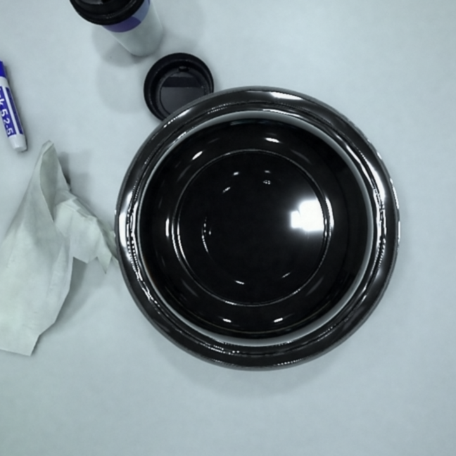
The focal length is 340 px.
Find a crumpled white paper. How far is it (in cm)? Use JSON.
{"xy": [16, 291], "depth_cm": 41.3}
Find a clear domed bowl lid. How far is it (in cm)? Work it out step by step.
Position in the image: (249, 242)
Edge pixels: (171, 342), (343, 114)
Apparent size = sqrt((343 - 171)**2 + (342 - 114)**2) = 286 px
Physical size ~ 25.4 cm
Distance from the camera = focal length * physical size / apparent size = 340 * 25.4 / 286 = 30.2 cm
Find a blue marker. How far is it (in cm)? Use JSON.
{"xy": [16, 136], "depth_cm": 41.6}
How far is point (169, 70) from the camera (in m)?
0.413
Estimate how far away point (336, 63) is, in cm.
39.4
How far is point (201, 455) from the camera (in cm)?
40.6
